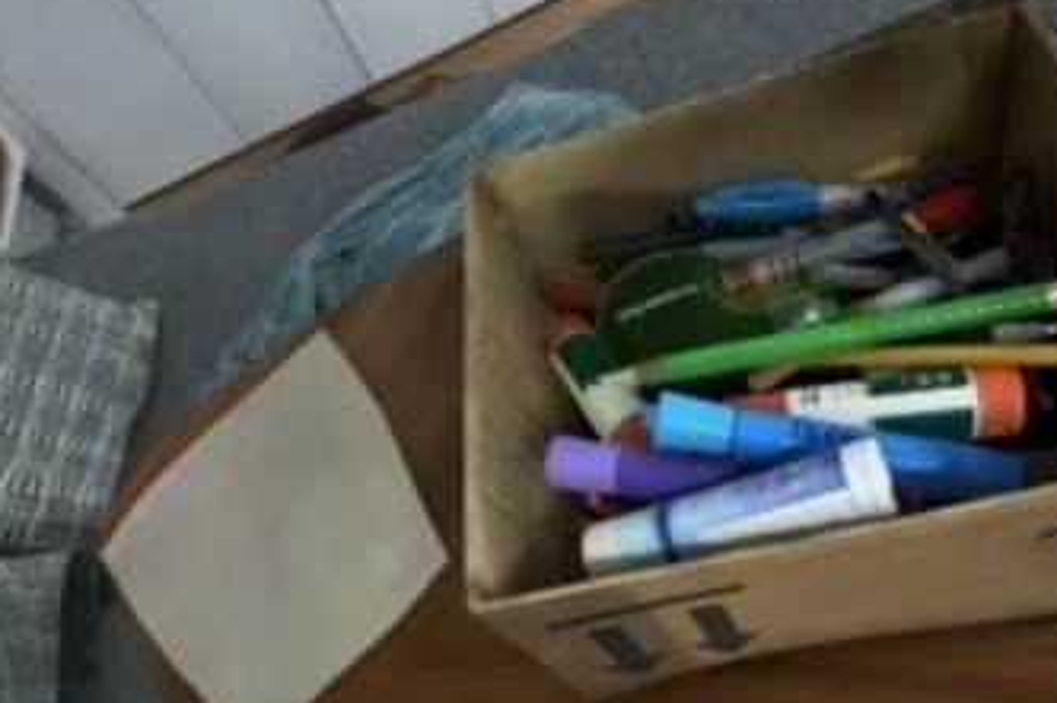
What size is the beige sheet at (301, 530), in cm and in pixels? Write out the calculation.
Actual span ≈ 14.4 cm
Edges: (165, 653), (397, 445)
Span in pixels = √((397 − 165)² + (653 − 445)²) = 312 px
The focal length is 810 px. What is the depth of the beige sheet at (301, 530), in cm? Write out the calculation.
Distance = focal length × actual span ÷ span in pixels = 810 × 14.4 ÷ 312 = 37.4 cm
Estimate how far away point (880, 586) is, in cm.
25.3
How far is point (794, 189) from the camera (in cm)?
34.5
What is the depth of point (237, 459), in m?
0.438
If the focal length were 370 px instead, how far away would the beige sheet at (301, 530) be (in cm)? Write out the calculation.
Distance = focal length × actual span ÷ span in pixels = 370 × 14.4 ÷ 312 = 17.1 cm
